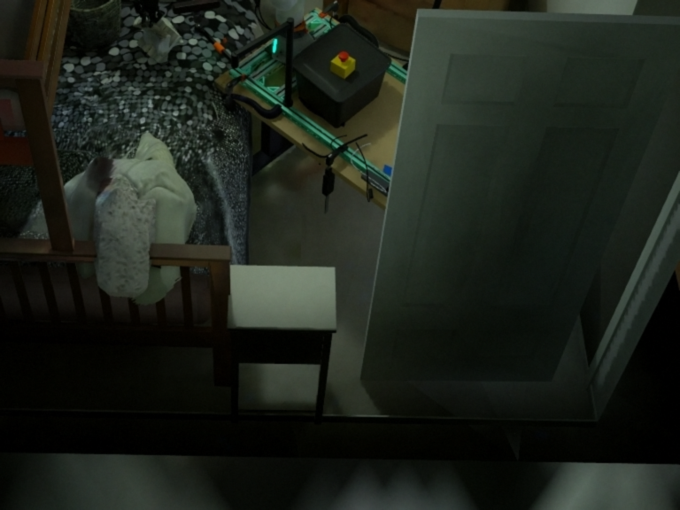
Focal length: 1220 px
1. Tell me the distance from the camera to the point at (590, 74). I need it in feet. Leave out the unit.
12.0
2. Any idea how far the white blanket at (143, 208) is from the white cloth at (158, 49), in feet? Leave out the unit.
3.0
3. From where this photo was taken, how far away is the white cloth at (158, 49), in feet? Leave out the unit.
16.2
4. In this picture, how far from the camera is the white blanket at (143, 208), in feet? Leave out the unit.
14.1
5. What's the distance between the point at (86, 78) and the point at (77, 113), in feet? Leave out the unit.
0.7
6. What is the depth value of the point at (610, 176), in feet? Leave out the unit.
13.3
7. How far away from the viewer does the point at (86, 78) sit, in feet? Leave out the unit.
16.2
